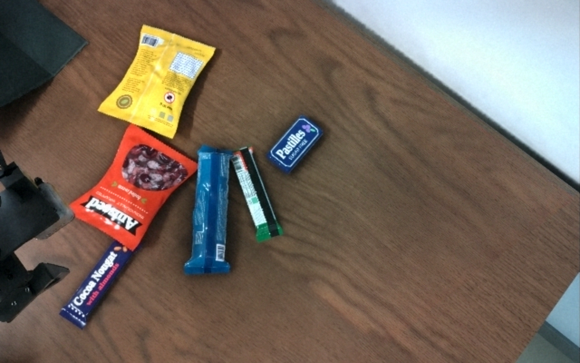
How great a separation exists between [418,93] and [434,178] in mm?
131

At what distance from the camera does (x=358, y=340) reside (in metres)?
0.84

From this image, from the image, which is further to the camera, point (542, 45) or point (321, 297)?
point (321, 297)

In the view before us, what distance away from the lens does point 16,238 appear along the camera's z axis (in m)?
0.57

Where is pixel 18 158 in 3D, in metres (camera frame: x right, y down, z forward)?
(-0.386, -0.033, 0.902)

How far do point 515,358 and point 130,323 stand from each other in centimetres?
51.2

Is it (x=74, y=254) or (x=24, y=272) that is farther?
(x=74, y=254)

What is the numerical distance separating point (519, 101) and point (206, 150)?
1.444 ft

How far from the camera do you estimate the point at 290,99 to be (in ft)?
3.07

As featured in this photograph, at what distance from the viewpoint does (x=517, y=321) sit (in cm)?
85.4

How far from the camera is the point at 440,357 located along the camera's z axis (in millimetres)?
839

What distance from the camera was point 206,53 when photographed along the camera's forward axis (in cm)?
93.9

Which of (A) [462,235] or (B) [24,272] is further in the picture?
(A) [462,235]

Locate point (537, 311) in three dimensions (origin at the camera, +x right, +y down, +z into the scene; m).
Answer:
(0.336, 0.176, 0.858)

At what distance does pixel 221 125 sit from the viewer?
3.025 ft

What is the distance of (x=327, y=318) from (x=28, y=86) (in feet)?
1.76

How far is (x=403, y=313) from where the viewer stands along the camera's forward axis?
854 millimetres
